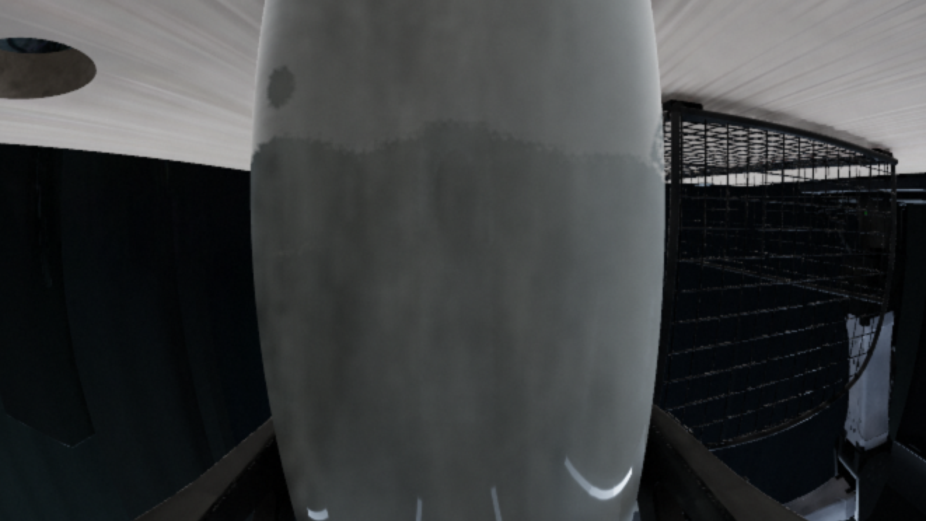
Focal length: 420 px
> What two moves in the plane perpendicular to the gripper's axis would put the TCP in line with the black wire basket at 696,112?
93 mm to the right and 62 mm up.
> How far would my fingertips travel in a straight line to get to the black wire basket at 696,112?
Approximately 146 mm.
